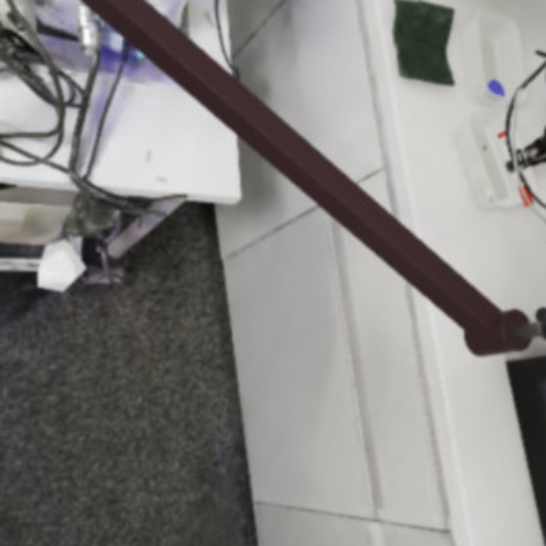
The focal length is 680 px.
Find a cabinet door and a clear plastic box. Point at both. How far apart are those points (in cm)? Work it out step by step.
Cabinet door: at (329, 435), depth: about 134.2 cm
Clear plastic box: at (496, 38), depth: about 130.0 cm
Gap across the image: about 83.9 cm
Depth gap = 134.2 - 130.0 = 4.2 cm
Total distance = sqrt(gap across the image^2 + depth gap^2) = sqrt(83.9^2 + 4.2^2) = 84.0 cm
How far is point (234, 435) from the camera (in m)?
1.780
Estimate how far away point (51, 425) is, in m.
1.546
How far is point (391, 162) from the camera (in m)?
1.139
